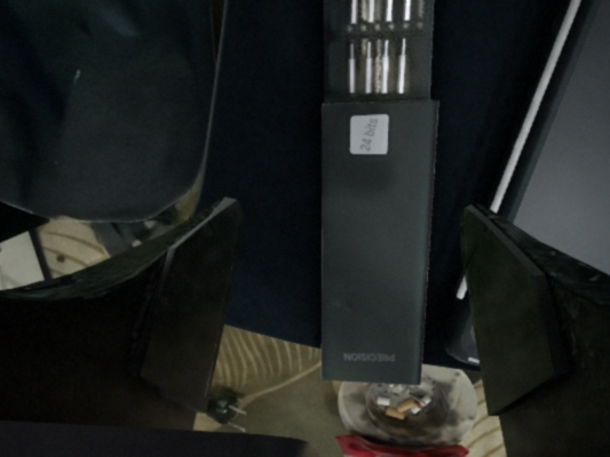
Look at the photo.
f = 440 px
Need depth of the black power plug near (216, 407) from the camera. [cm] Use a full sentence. Measured from the camera, the black power plug near (216, 407) is 50.9 cm away.
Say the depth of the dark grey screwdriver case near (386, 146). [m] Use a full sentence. The dark grey screwdriver case near (386, 146) sits 0.212 m from the camera.
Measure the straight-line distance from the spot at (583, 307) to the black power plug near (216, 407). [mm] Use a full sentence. The direct distance between the spot at (583, 307) and the black power plug near (216, 407) works out to 498 mm.
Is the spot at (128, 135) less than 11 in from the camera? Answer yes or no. no
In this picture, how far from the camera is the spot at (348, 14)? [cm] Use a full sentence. Measured from the camera, the spot at (348, 14) is 20.1 cm away.
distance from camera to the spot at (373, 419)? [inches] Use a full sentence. The distance from the camera to the spot at (373, 419) is 18.5 in.
